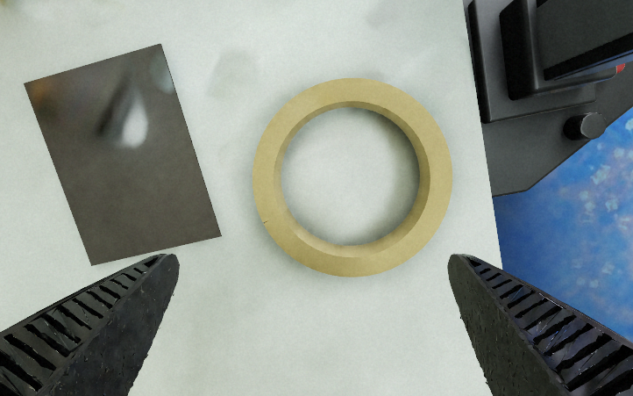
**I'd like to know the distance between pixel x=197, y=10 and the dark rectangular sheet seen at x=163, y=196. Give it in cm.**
10.1

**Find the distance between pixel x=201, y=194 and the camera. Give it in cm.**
17.2

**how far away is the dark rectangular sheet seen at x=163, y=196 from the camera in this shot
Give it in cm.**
17.4

